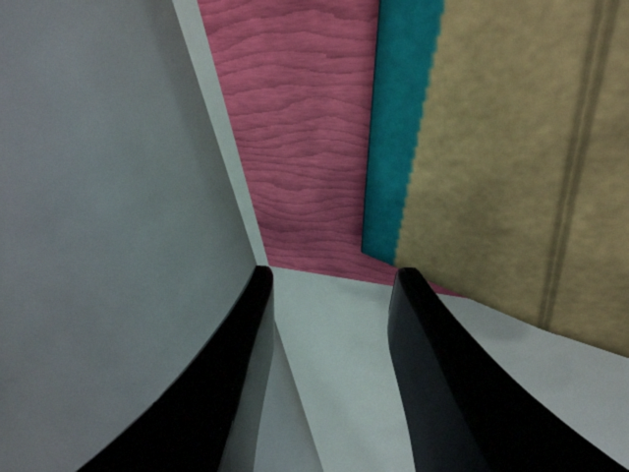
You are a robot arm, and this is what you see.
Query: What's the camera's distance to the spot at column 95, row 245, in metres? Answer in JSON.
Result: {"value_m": 0.205}
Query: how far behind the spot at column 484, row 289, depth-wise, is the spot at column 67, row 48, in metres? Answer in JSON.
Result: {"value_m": 0.046}
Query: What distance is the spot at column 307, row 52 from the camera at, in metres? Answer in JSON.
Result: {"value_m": 0.123}
